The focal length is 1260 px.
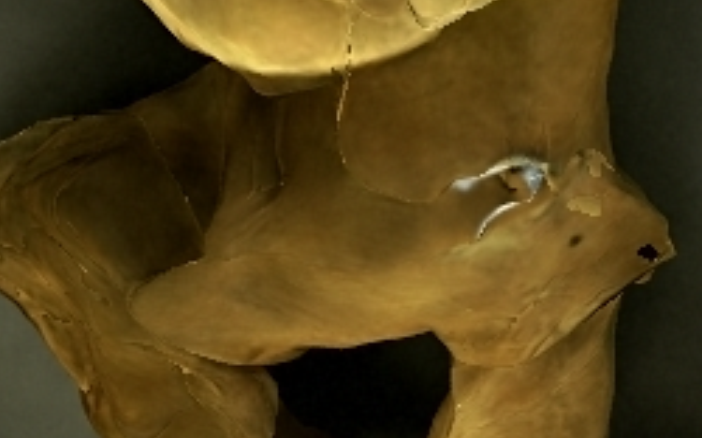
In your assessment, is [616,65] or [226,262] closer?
[226,262]

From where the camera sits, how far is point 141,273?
197 mm

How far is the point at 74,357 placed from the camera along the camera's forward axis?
22.6 centimetres

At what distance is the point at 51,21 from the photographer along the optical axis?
0.715ft

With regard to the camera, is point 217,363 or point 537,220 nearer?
point 537,220

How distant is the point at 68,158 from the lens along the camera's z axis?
20.8 centimetres

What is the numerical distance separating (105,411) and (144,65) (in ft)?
0.201

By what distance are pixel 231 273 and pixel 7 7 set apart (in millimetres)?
63

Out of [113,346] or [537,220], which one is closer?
[537,220]

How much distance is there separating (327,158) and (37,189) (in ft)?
0.179

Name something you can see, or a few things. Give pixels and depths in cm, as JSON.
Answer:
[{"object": "brown moose plushie", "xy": [301, 178], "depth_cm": 18.1}]

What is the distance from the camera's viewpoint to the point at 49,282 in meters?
0.214

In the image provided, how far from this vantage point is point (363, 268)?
0.184 metres

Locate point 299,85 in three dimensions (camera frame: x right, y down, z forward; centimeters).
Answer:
(-0.7, -1.8, 16.9)

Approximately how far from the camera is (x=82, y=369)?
226mm

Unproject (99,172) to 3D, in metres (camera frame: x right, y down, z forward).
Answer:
(-0.040, -0.007, 0.202)

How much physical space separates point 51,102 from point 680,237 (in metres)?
0.121

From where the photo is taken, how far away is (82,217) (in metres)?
0.201
